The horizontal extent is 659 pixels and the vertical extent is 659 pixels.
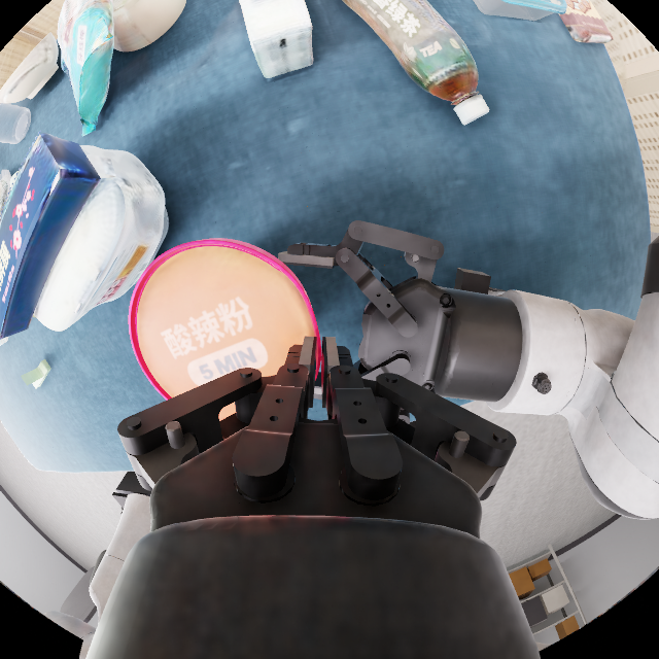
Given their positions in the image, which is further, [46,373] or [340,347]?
[46,373]

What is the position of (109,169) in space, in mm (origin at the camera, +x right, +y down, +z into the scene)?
(-153, -112, 146)

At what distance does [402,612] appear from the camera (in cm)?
1.8

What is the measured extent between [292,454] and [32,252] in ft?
0.68

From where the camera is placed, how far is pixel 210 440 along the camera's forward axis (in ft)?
0.31

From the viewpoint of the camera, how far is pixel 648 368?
84mm

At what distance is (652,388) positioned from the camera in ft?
0.26

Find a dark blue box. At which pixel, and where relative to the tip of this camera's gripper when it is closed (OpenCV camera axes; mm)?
(72,178), offset (-144, -103, -46)

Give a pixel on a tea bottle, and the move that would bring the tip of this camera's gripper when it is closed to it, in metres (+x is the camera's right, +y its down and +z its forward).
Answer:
[436,71], offset (0.093, -0.228, 0.012)

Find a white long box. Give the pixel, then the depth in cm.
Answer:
(285, 47), 15.8 cm

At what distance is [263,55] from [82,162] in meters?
0.16

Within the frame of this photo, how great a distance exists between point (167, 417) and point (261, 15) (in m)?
0.27

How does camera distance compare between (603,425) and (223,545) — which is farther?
(603,425)

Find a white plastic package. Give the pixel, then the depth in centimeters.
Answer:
(105, 226), 15.2 centimeters

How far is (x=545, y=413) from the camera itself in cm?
16.4

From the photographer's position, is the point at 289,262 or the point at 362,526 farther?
the point at 289,262

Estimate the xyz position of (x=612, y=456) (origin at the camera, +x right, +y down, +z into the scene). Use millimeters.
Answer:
(154, 69, 98)

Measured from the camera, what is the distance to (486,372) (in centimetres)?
15.8

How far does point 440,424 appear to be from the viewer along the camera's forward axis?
8.9 cm

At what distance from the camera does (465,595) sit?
2.1cm

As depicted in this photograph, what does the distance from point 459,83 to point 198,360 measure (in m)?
0.29
